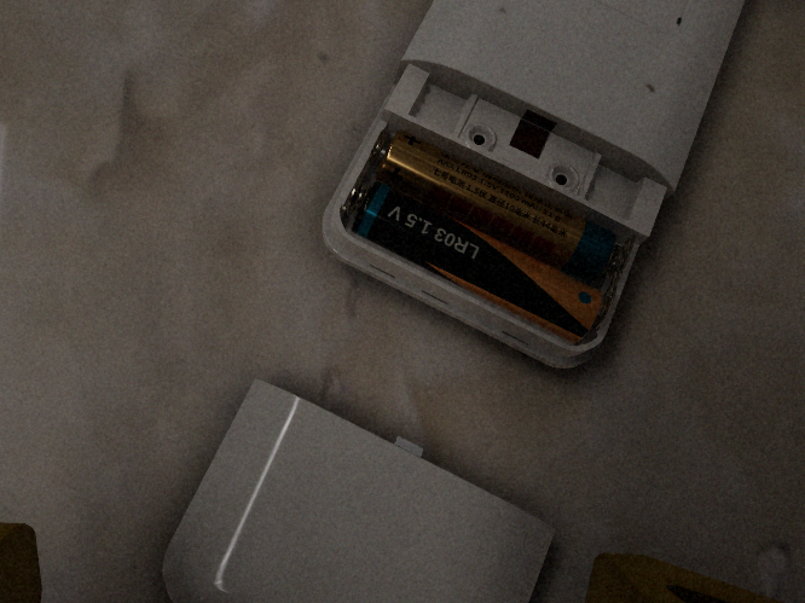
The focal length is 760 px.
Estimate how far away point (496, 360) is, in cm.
13.8
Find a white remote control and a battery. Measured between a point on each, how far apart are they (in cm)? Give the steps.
White remote control: pixel (585, 74), depth ≈ 13.4 cm
Battery: pixel (533, 296), depth ≈ 12.5 cm
Difference in the image plane ≈ 4.0 cm
Depth difference = 13.4 - 12.5 = 0.9 cm
Straight-line distance = sqrt(difference in the image plane^2 + depth difference^2) = sqrt(4.0^2 + 0.9^2) = 4.1 cm
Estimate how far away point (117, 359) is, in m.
0.13
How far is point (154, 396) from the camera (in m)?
0.13
